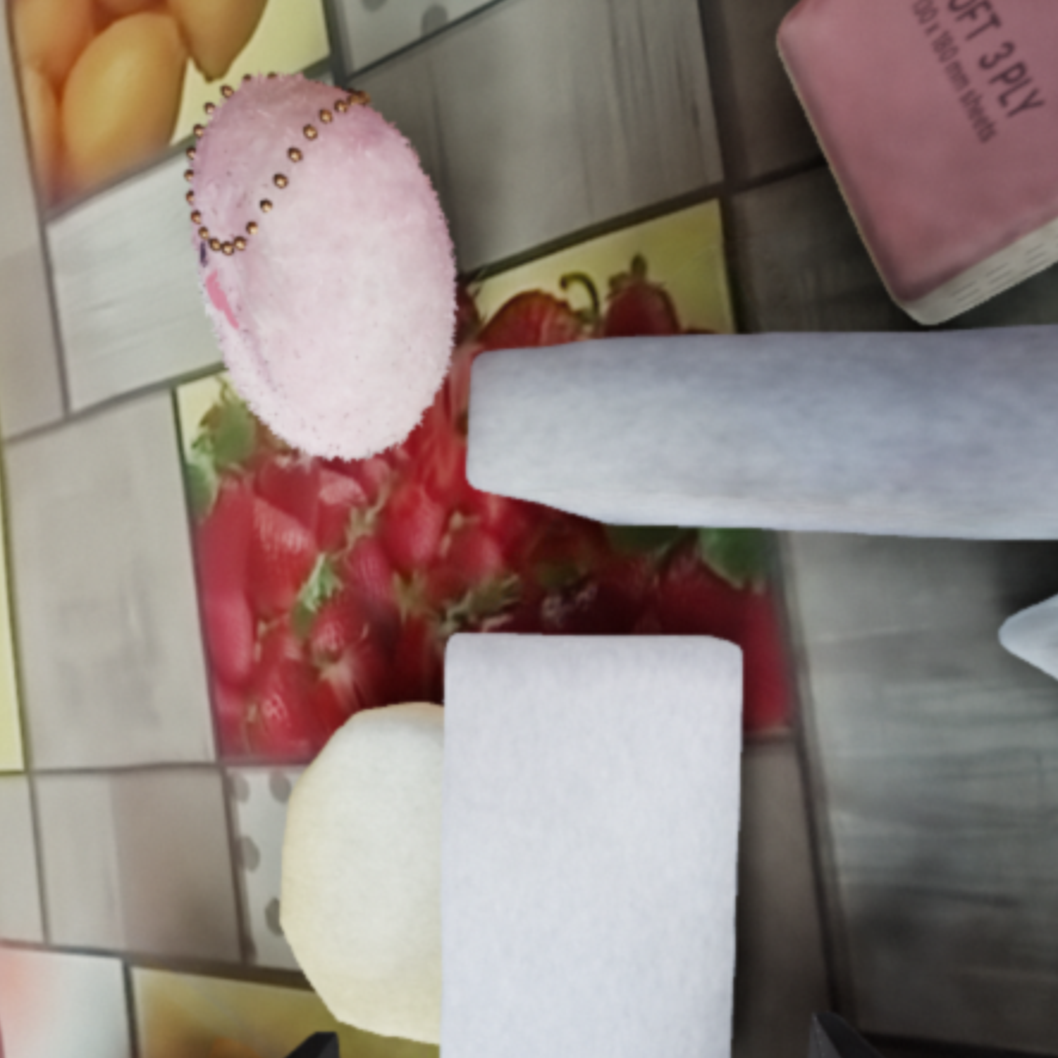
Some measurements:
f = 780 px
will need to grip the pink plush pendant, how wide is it about 4.6 cm
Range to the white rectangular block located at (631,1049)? about 13.2 cm
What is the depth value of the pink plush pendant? about 12.7 cm
